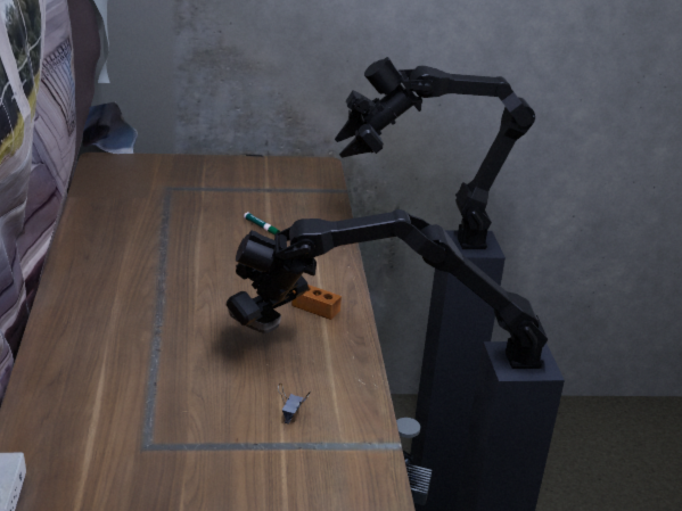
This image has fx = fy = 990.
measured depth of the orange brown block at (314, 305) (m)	2.17
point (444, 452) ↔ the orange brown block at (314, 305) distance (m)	0.82
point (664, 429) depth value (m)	3.29
